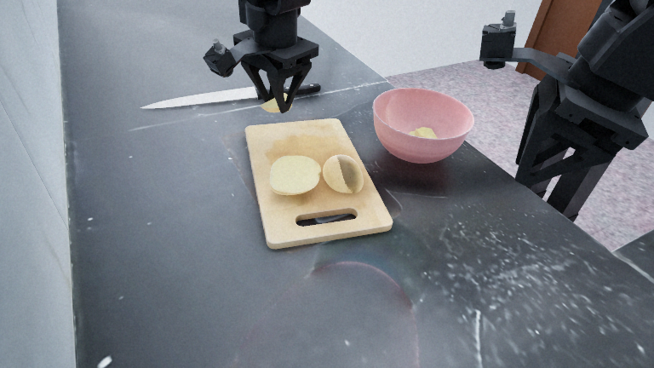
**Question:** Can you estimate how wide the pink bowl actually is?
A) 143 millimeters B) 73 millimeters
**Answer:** A

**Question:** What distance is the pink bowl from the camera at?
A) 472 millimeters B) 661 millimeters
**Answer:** B

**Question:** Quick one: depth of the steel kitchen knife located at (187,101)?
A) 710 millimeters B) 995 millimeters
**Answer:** A

